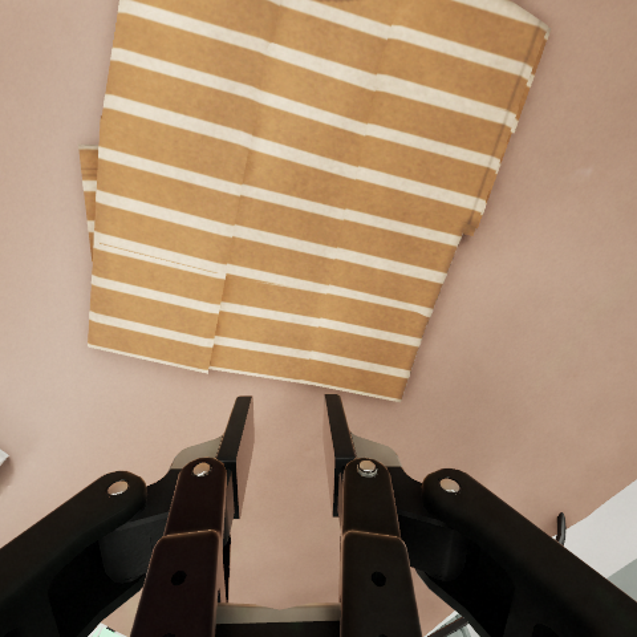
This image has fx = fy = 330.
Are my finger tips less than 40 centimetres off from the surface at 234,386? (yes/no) Yes
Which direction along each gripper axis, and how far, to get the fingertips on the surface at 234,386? Left: 4.7 centimetres, down: 5.5 centimetres and forward: 12.9 centimetres
